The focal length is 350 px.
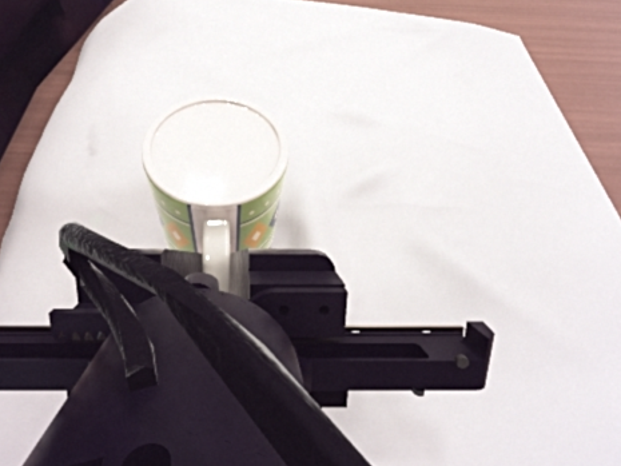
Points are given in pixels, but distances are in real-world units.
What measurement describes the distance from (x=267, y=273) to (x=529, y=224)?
29.2 centimetres

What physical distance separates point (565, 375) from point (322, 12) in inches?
17.00

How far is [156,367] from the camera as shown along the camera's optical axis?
0.057 meters

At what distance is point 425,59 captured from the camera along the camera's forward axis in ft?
1.401

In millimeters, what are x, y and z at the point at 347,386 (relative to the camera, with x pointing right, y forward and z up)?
(8, 109, -45)

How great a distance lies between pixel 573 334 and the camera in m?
0.296

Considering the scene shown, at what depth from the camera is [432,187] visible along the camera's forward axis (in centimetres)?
33.8

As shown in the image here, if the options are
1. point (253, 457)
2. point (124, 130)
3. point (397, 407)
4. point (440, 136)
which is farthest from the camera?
point (440, 136)

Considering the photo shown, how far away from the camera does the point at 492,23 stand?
0.489m

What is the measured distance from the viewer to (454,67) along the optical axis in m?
0.428

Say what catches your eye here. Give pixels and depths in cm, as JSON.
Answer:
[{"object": "coffee cup", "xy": [237, 191], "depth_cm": 16.7}]

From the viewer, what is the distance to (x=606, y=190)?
0.376 meters

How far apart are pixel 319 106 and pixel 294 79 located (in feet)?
0.157

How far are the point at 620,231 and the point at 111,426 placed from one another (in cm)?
41.0

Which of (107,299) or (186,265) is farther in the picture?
(186,265)

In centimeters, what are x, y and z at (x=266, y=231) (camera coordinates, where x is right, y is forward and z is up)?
(-3.0, 21.1, 0.1)

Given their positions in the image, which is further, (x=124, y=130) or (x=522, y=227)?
(x=522, y=227)

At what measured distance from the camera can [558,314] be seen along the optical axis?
0.988 ft
